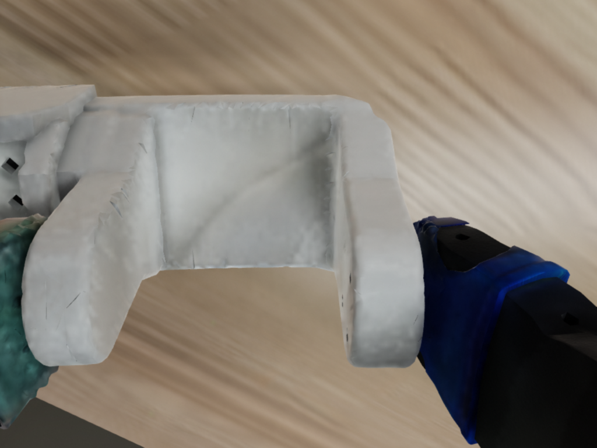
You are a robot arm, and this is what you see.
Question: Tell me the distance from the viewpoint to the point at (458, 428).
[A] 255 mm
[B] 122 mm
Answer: [A] 255 mm

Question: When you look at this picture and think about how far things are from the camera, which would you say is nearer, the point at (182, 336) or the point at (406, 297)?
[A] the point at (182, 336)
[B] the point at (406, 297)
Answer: [B] the point at (406, 297)

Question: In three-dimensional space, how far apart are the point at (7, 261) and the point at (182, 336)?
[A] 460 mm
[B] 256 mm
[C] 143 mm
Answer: [C] 143 mm

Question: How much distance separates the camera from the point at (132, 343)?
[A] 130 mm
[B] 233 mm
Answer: [B] 233 mm

